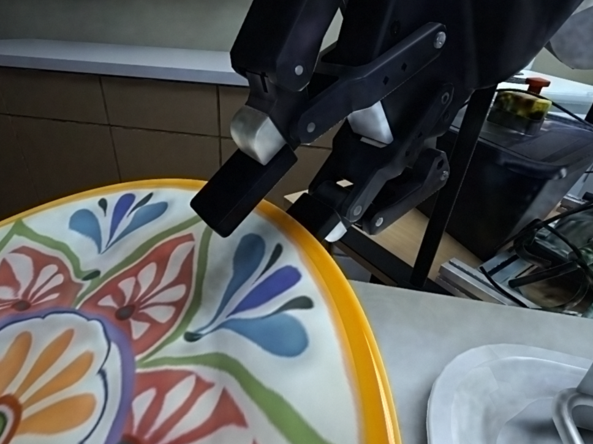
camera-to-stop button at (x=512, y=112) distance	0.634m
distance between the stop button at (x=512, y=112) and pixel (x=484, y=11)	0.616m
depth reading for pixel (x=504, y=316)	0.223m
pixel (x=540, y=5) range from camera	0.115m
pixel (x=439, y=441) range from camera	0.131m
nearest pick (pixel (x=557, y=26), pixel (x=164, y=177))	pixel (x=557, y=26)
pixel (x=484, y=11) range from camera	0.126m
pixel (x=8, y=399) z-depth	0.113m
